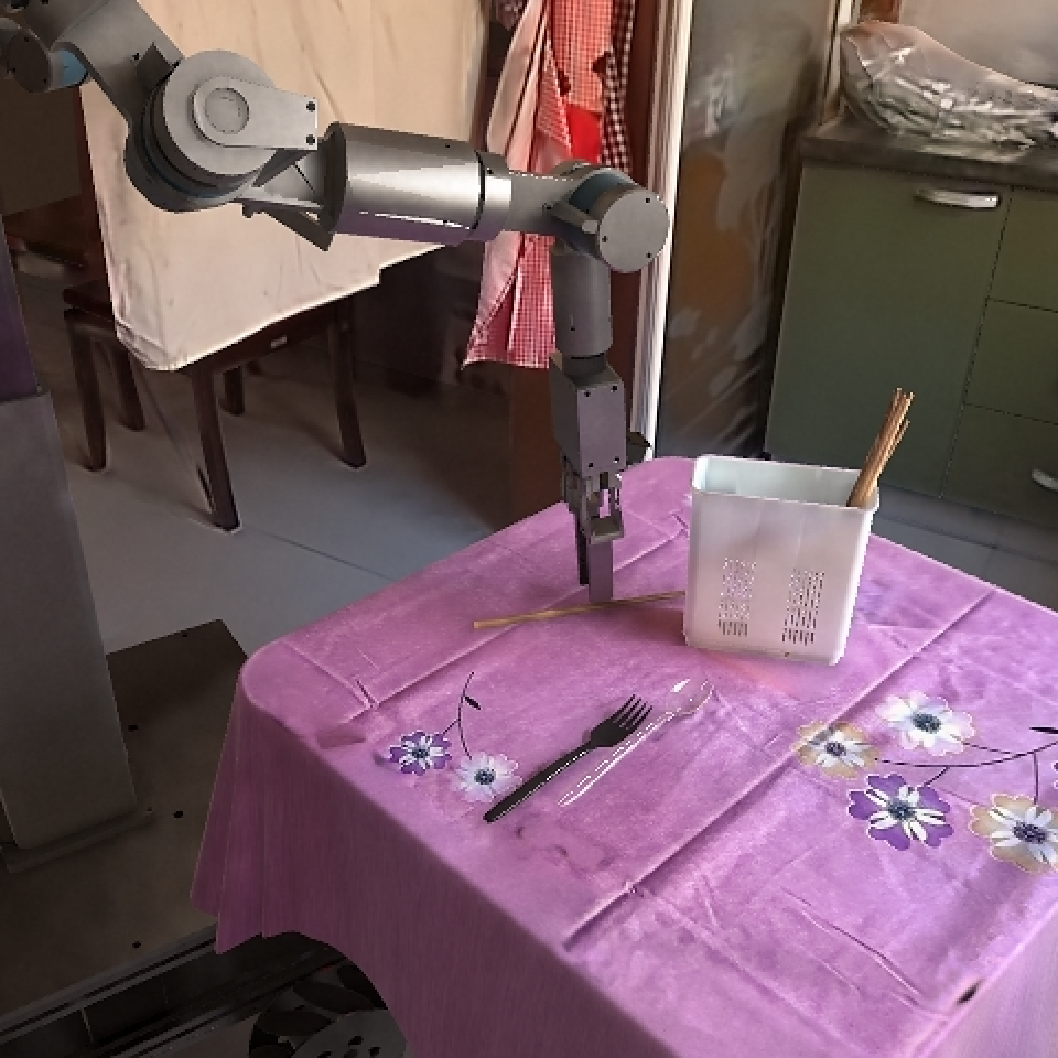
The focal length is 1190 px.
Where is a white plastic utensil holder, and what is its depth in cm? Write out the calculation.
Position in the image: (803, 521)
Edge pixels: (767, 656), (787, 463)
Size in pixels = √((787 − 767)² + (656 − 463)²) = 194 px
Physical size ≈ 17.1 cm
Distance from the camera = focal length × physical size / size in pixels = 1190 × 17.1 / 194 = 104.9 cm
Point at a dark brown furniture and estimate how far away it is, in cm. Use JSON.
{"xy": [349, 419], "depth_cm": 284.7}
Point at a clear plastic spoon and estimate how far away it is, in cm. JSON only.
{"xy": [702, 688], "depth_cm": 99.9}
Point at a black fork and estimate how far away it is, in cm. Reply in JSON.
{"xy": [514, 799], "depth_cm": 88.7}
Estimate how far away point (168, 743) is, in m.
1.556
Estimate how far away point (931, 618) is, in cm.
109.3
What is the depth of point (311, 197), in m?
0.786
